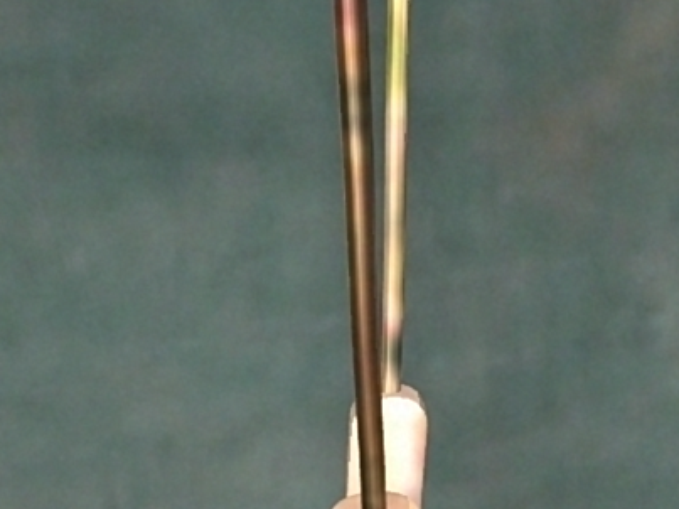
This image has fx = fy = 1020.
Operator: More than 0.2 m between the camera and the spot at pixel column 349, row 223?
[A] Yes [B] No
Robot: [B]
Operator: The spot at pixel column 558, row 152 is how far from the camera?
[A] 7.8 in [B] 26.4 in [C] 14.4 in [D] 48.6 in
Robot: [A]
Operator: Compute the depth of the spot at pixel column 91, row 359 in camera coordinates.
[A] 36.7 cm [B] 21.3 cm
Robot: [B]
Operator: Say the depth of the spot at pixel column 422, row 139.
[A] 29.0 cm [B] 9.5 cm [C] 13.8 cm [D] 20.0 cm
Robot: [D]
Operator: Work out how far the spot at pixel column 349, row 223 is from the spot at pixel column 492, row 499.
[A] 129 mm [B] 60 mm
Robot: [A]
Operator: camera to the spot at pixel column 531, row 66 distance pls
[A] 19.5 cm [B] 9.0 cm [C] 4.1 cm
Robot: [A]
